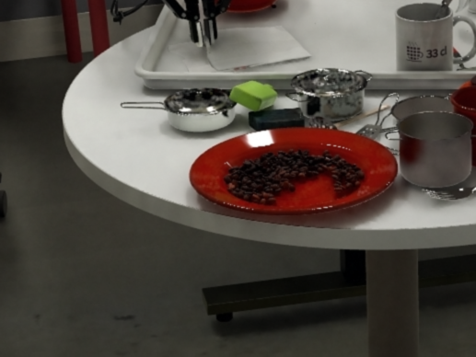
- checking depth order, the white towel located at (267, 40) or the silver metal container located at (449, 147) nearer the camera?
- Looks like the silver metal container.
- What's the grasp width for the silver metal container located at (449, 147)? (Unit: m)
- Approximately 0.10 metres.
